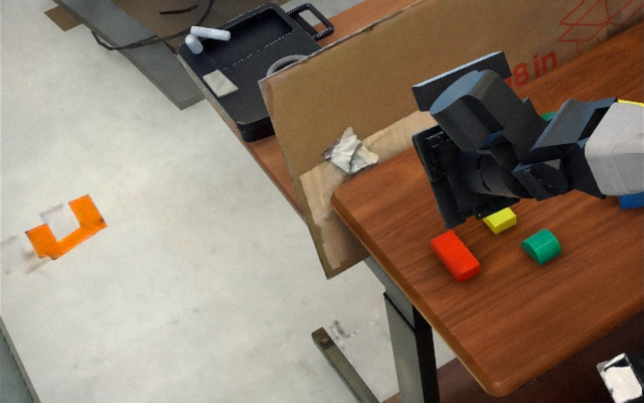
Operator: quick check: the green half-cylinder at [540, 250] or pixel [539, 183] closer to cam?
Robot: pixel [539, 183]
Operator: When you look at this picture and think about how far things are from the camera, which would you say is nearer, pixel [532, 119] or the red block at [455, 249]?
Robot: pixel [532, 119]
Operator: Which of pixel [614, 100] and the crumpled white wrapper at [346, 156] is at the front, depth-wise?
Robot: pixel [614, 100]
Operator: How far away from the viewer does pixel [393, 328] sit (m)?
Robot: 1.61 meters
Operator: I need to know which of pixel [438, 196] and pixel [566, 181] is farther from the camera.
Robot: pixel [438, 196]
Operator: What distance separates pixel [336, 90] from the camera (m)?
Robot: 1.40 meters
